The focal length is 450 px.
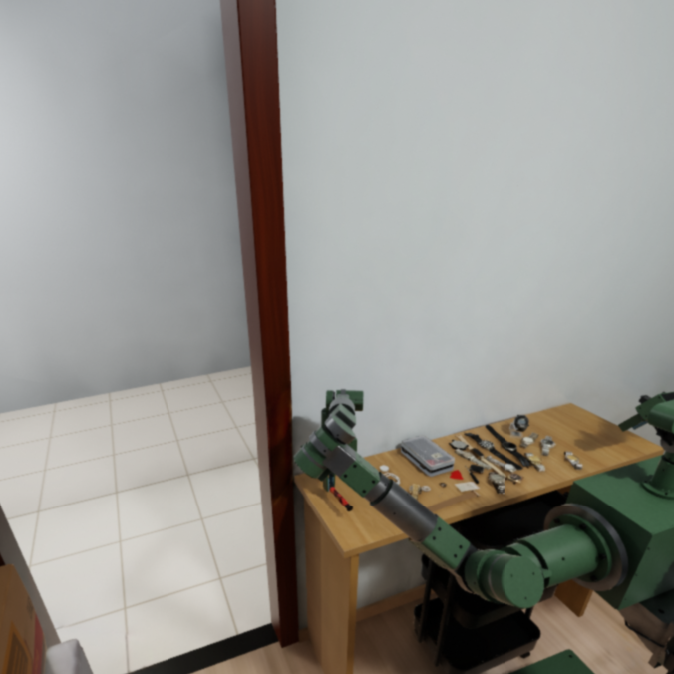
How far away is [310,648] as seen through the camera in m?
1.64

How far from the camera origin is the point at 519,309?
160.9 centimetres

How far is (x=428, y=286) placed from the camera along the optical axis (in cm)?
141.0

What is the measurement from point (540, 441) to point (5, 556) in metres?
1.69

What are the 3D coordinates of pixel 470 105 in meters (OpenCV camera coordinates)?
(0.303, -0.540, 1.297)

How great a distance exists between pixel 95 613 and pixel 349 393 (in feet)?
5.33

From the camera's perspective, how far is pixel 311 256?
120.8cm

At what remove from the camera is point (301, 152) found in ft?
3.68

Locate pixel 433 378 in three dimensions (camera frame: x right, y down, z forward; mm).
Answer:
(291, 165, 1536)

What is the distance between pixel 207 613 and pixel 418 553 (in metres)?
0.94

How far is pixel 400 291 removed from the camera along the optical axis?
4.488ft

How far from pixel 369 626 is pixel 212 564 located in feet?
2.60

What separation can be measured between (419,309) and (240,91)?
733 millimetres

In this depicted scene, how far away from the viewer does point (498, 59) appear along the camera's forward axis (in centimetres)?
129.5

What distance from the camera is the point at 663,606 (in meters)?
0.91

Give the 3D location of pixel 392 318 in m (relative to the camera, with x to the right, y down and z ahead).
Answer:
(0.140, -0.026, 1.384)

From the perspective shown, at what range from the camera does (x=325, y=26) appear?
3.527ft

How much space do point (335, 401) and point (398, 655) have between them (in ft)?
4.25
